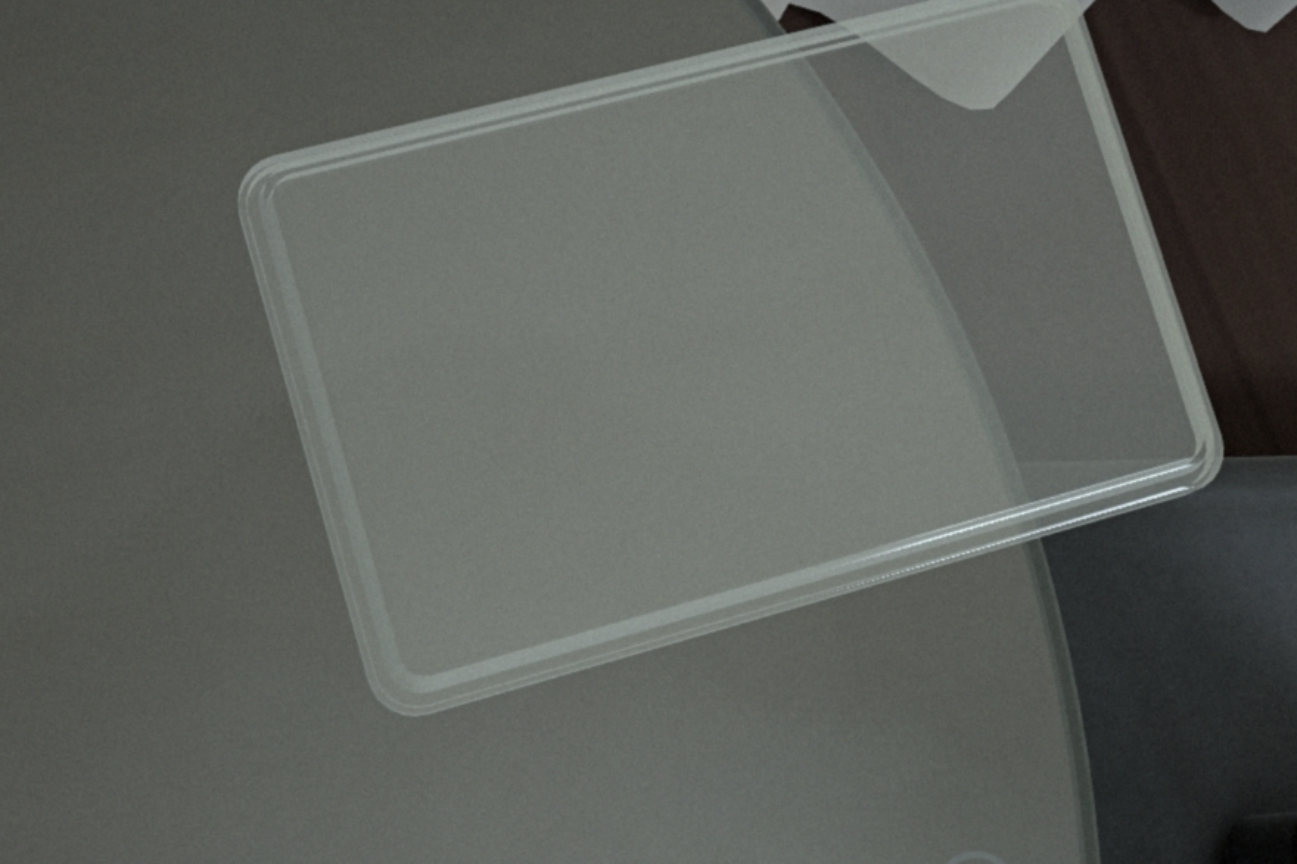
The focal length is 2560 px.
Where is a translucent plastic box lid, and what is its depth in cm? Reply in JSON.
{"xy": [475, 348], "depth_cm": 47.9}
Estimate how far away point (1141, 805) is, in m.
1.06
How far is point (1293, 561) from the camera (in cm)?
109.3
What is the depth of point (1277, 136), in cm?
133.6
